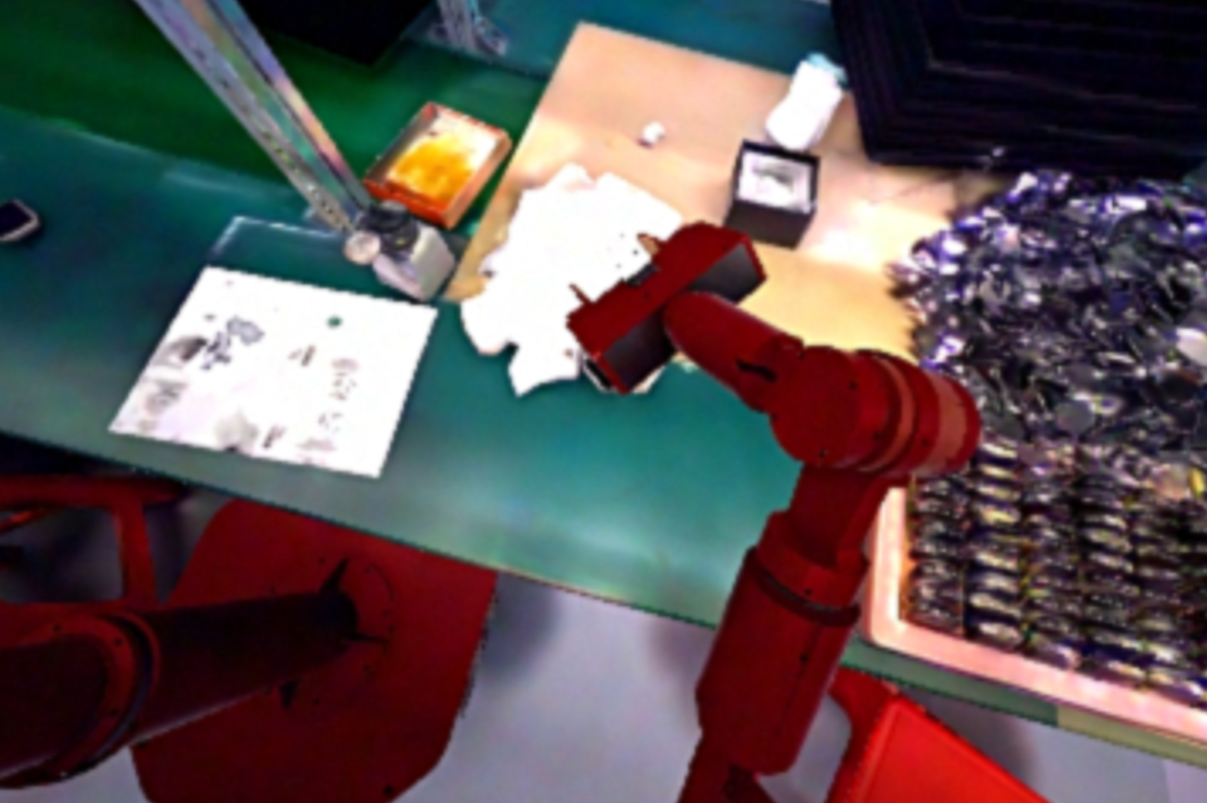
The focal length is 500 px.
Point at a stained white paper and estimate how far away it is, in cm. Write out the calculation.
Pixel: (350, 398)
Edges: (159, 348), (406, 394)
Size in pixels = √((406 − 159)² + (394 − 348)²) = 251 px
Real size ≈ 26.8 cm
Distance from the camera = focal length × real size ÷ size in pixels = 500 × 26.8 ÷ 251 = 53.4 cm
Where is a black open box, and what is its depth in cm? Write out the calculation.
Pixel: (761, 198)
Edges: (763, 243), (783, 149)
Size in pixels = √((783 − 763)² + (243 − 149)²) = 96 px
Real size ≈ 12.4 cm
Distance from the camera = focal length × real size ÷ size in pixels = 500 × 12.4 ÷ 96 = 64.6 cm
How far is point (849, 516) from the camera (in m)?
0.253
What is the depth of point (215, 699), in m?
0.605
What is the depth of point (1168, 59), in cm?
59.7
